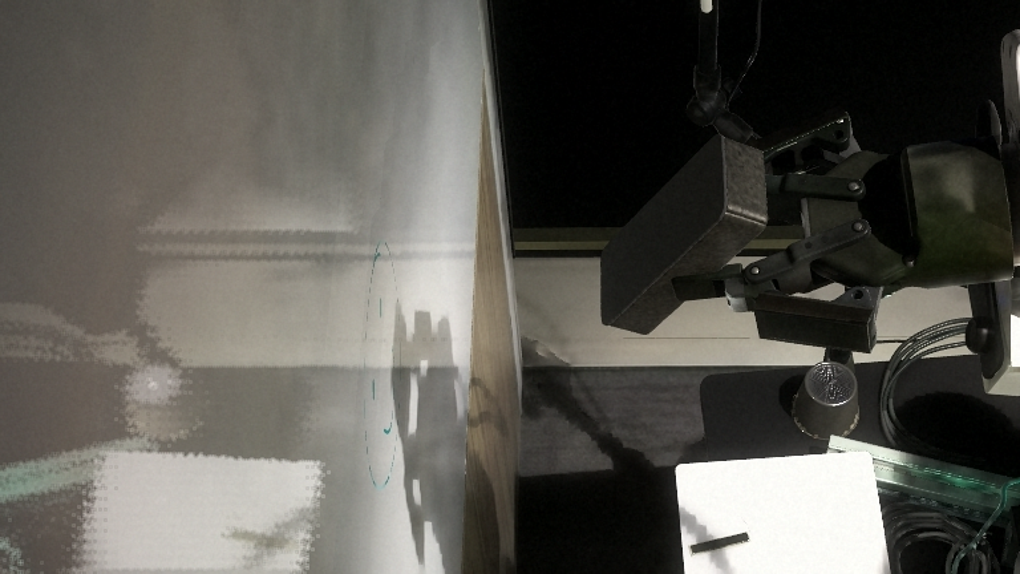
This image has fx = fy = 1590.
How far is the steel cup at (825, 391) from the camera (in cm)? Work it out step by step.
Physical size: about 8.8 cm
Endpoints: (825, 361), (825, 440)
Apparent size = 440 - 361 = 79 px
Distance = focal length * physical size / apparent size = 1590 * 8.8 / 79 = 177.1 cm
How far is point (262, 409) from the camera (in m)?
0.636
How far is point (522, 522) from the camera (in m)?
2.480
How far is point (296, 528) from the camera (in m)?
0.705
